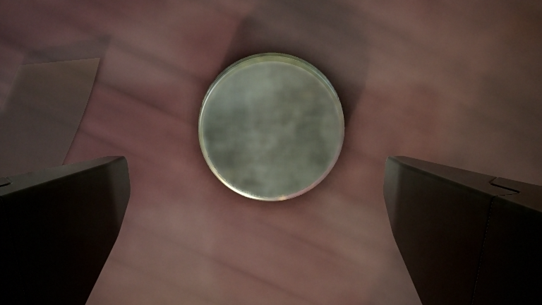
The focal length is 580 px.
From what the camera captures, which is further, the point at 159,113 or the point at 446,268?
the point at 159,113

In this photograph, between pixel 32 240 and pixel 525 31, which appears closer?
pixel 32 240

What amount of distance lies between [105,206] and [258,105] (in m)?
0.062

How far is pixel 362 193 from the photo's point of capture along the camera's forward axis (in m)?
0.184

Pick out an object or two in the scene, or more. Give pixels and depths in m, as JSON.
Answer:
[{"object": "metal jar lid", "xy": [293, 107], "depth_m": 0.168}]

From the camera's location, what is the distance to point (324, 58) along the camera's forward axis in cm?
17.6

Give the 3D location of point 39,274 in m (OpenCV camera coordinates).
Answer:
(-0.038, 0.020, 0.096)

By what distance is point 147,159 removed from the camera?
0.594 feet

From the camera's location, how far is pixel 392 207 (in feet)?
0.424

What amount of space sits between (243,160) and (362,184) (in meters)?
0.040

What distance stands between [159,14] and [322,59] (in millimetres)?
51

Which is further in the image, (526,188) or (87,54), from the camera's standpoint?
(87,54)

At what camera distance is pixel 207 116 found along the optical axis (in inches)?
6.63

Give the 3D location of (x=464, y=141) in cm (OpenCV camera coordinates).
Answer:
(6.1, -0.3, 18.1)

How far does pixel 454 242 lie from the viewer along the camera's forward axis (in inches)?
3.83

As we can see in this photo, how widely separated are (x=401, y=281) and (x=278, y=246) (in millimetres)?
42

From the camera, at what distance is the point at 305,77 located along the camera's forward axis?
0.167 m

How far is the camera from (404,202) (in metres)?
0.121
